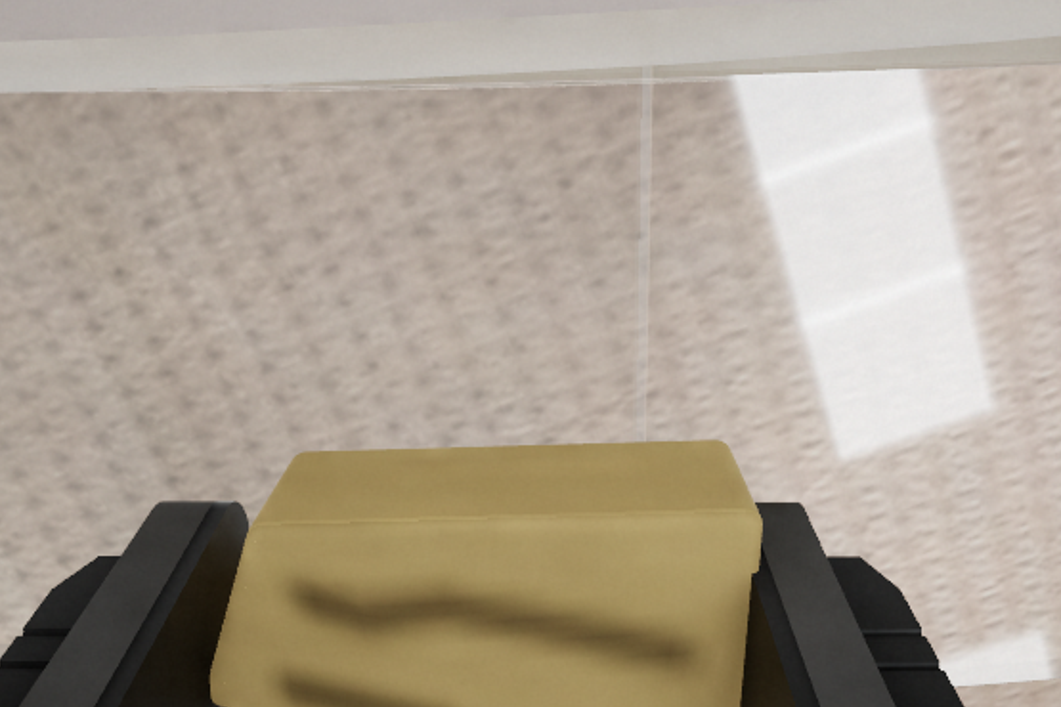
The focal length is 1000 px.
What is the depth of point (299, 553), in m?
0.079
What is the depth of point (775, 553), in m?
0.083
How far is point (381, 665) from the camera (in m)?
0.083
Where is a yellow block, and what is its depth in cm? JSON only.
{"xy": [635, 660], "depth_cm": 8.3}
